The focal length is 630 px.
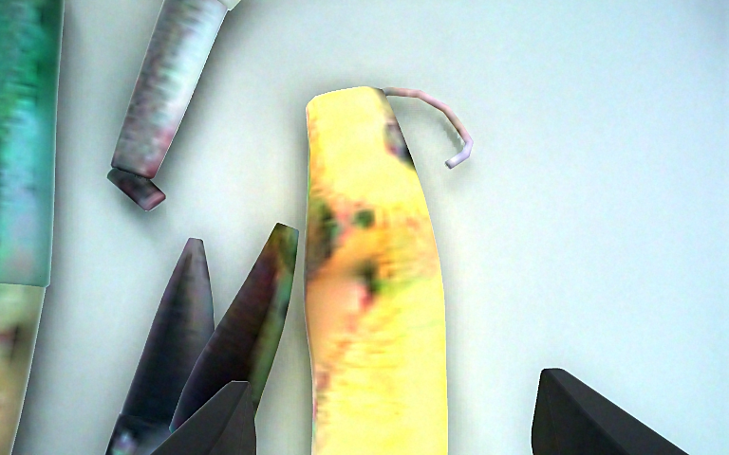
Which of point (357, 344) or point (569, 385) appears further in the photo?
point (357, 344)

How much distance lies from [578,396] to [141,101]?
0.291 feet

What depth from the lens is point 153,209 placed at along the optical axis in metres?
0.116

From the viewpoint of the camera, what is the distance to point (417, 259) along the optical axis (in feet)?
0.354

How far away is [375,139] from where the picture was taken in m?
0.111

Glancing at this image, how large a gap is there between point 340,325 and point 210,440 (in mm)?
39

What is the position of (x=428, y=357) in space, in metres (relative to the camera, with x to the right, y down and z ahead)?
(0.011, 0.022, 0.106)

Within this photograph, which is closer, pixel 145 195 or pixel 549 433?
pixel 549 433

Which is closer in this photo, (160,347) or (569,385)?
(569,385)

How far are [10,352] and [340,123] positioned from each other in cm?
6.8

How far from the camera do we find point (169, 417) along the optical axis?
10.8cm

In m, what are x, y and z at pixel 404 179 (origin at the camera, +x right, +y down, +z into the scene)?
(0.007, -0.008, 0.110)

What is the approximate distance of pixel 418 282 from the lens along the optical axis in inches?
4.23

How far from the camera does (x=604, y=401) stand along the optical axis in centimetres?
7.5

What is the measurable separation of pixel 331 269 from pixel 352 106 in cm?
2.9

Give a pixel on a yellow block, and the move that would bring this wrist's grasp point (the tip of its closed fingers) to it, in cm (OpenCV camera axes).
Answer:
[390,400], offset (0.0, 0.2, 1.2)

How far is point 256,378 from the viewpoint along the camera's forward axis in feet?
0.342

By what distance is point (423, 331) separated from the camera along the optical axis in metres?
0.107
